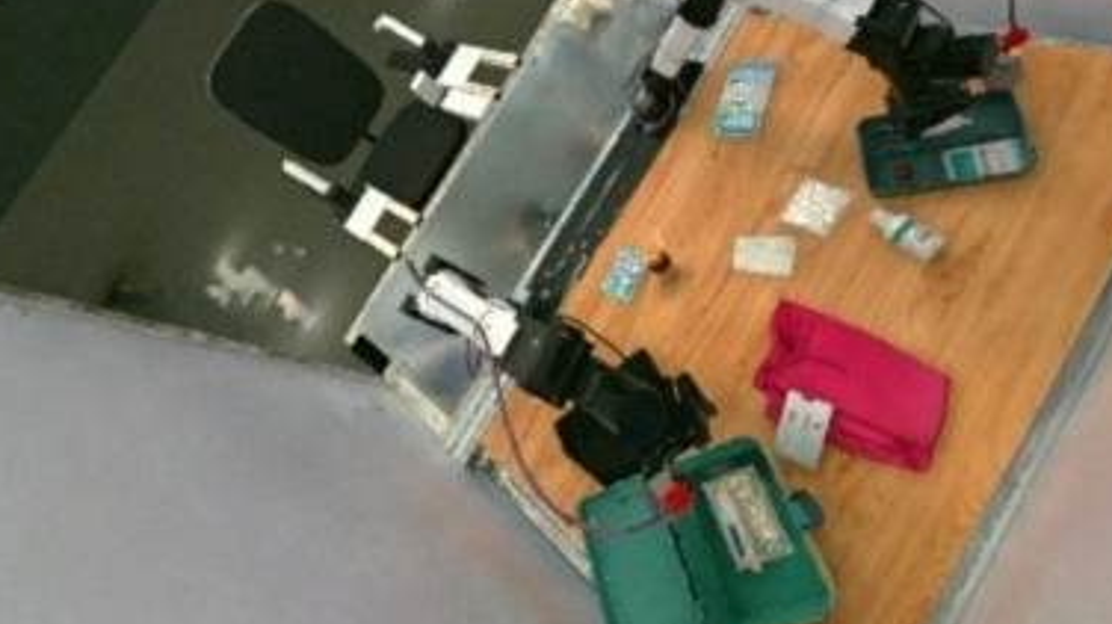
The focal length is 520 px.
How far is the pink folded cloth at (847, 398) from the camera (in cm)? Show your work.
Real span ≈ 18.3 cm
Edges: (828, 446), (874, 334)
Span in pixels = √((874 - 828)² + (446 - 334)²) = 121 px
Depth = focal length × real span / span in pixels = 520 × 18.3 / 121 = 78.6 cm
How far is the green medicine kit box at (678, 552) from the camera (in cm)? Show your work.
Real span ≈ 35.5 cm
Edges: (592, 574), (824, 516)
Span in pixels = √((824 - 592)² + (574 - 516)²) = 239 px
Depth = focal length × real span / span in pixels = 520 × 35.5 / 239 = 77.2 cm
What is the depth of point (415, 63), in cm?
191.0
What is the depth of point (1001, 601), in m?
0.555
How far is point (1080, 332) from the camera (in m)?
0.701
